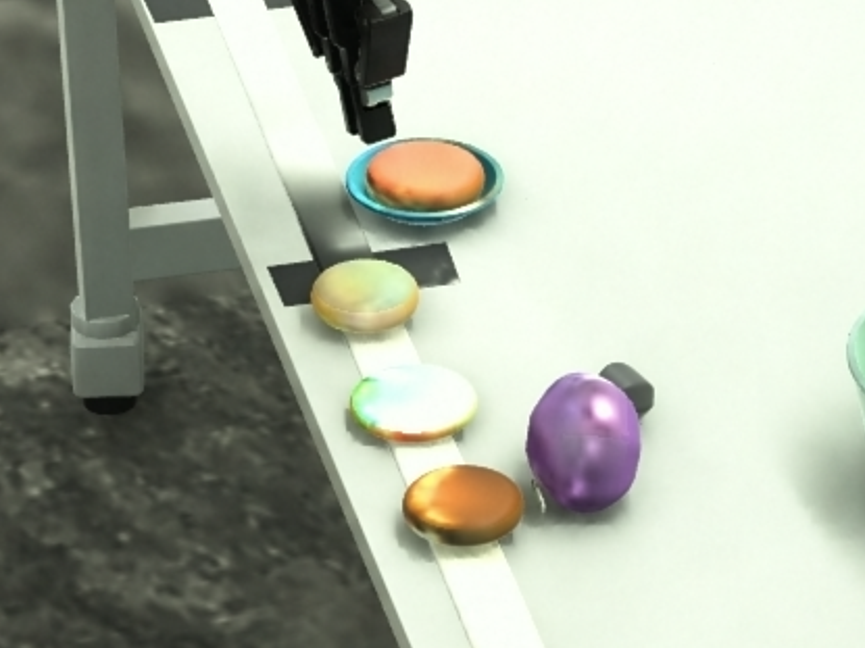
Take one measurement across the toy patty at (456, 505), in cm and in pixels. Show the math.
True size ≈ 6.4 cm
Endpoints: (402, 505), (522, 505)
Apparent size = 522 − 402 = 120 px
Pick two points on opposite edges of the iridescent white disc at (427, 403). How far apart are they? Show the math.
True size ≈ 7.0 cm
Endpoints: (350, 403), (476, 403)
Apparent size = 476 − 350 = 126 px
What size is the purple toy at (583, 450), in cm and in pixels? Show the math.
True size ≈ 7.5 cm
Endpoints: (583, 372), (583, 512)
Apparent size = 512 − 372 = 140 px
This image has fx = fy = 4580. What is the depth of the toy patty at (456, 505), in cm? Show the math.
Distance = focal length × true size ÷ apparent size = 4580 × 6.4 ÷ 120 = 244.3 cm
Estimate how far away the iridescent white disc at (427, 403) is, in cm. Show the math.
Distance = focal length × true size ÷ apparent size = 4580 × 7.0 ÷ 126 = 254.4 cm
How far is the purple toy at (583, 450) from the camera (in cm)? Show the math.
Distance = focal length × true size ÷ apparent size = 4580 × 7.5 ÷ 140 = 245.4 cm
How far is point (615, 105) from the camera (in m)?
2.84
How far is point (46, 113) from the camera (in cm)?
445.6
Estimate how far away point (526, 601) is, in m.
2.39
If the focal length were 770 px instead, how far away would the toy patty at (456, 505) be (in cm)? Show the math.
Distance = focal length × true size ÷ apparent size = 770 × 6.4 ÷ 120 = 41.1 cm
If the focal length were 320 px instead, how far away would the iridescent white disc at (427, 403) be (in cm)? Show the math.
Distance = focal length × true size ÷ apparent size = 320 × 7.0 ÷ 126 = 17.8 cm
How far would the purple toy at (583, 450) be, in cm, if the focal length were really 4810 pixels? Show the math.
Distance = focal length × true size ÷ apparent size = 4810 × 7.5 ÷ 140 = 257.7 cm
